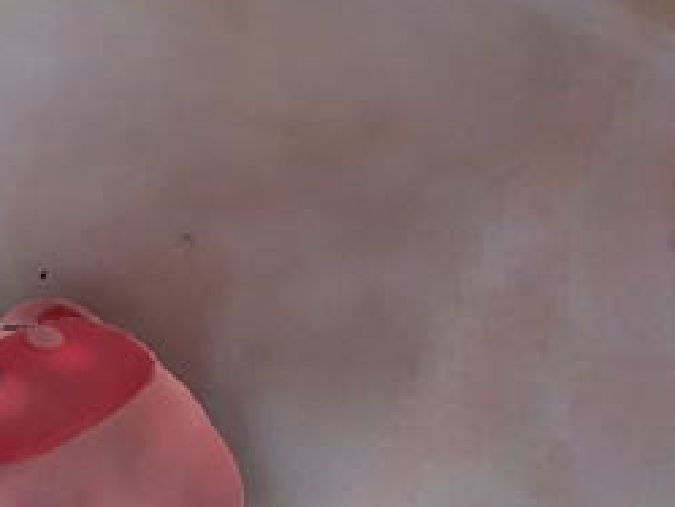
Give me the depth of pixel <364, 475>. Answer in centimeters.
Estimated at 14.3 centimeters.
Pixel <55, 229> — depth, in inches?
Around 5.1 inches.
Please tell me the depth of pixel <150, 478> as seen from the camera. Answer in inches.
4.2 inches, roughly.
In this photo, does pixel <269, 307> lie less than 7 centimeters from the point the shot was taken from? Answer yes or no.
No
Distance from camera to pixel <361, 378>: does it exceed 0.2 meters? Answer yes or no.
No
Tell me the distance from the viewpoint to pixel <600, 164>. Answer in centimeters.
About 13.6 centimeters.
